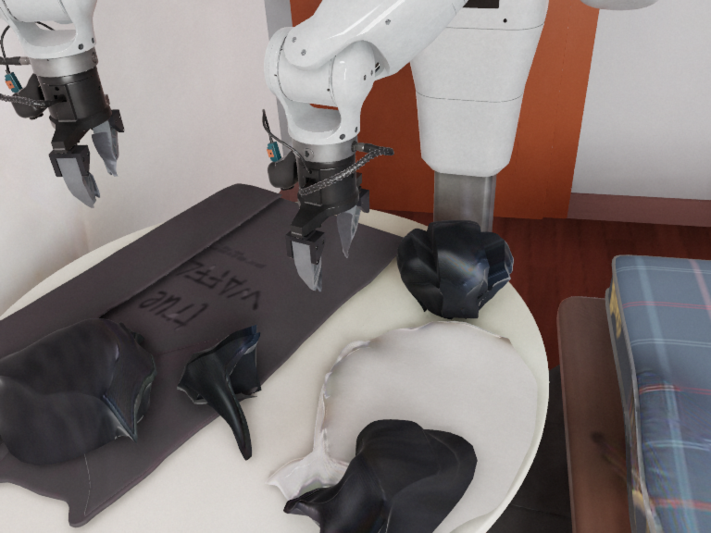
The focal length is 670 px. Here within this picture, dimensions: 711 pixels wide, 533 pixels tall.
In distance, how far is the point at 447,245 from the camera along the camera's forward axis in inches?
37.36

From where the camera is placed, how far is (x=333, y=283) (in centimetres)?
104.1

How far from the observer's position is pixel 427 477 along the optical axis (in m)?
0.673

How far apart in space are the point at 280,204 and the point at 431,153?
311 mm

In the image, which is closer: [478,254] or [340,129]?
[340,129]

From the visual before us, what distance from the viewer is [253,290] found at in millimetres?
1038

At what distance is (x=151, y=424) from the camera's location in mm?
821

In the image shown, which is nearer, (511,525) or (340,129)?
(340,129)

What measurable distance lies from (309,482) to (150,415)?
0.234 metres

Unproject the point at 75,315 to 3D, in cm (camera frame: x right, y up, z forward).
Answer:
(-41.5, -7.2, 99.1)

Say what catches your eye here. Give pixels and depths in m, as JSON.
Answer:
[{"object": "crumpled black cloth", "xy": [392, 460], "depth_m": 0.690}]

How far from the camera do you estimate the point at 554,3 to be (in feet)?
6.941

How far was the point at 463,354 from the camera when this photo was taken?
0.869 meters

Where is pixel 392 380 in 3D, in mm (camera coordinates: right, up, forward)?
(46, -143, 839)

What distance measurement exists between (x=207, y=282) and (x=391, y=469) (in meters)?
0.500

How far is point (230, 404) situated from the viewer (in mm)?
802

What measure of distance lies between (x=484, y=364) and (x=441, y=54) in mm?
465

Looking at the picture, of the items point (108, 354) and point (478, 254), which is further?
point (478, 254)
